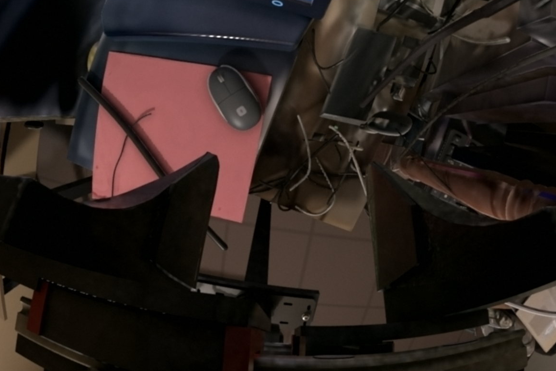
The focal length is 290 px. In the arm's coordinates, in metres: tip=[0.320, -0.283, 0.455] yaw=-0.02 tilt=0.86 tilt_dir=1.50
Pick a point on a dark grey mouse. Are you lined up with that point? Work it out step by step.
Dark grey mouse: at (226, 94)
Spot straight below the gripper: (279, 132)
Error right in the picture: about -0.074 m
Error up in the picture: about 0.053 m
Picture right, in the arm's axes = (cos(yaw), sin(yaw)) = (cos(-0.02), sin(-0.02)) = (1.000, -0.020)
Picture up, in the arm's axes = (-sin(yaw), cos(yaw)) = (0.020, 1.000)
Move = error right * picture right + error up * picture up = -0.074 * (1.000, -0.020) + 0.053 * (0.020, 1.000) = (-0.073, 0.054) m
Goal = tip + move = (0.320, -0.283) + (-0.073, 0.054) = (0.247, -0.229) m
Distance to move = sqrt((-0.073)^2 + 0.054^2) = 0.091 m
Lined up (within 0.02 m)? 0.091 >= 0.02, so no
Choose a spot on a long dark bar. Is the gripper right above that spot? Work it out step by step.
Long dark bar: at (93, 92)
Spot straight below the gripper: (279, 132)
Error right in the picture: about -0.294 m
Error up in the picture: about 0.061 m
Picture right, in the arm's axes = (cos(yaw), sin(yaw)) = (cos(-0.02), sin(-0.02)) = (1.000, -0.020)
Picture up, in the arm's axes = (-sin(yaw), cos(yaw)) = (0.020, 1.000)
Move = error right * picture right + error up * picture up = -0.294 * (1.000, -0.020) + 0.061 * (0.020, 1.000) = (-0.293, 0.067) m
Goal = tip + move = (0.320, -0.283) + (-0.293, 0.067) = (0.027, -0.216) m
Distance to move = sqrt((-0.293)^2 + 0.067^2) = 0.301 m
Lined up (within 0.02 m)? 0.301 >= 0.02, so no
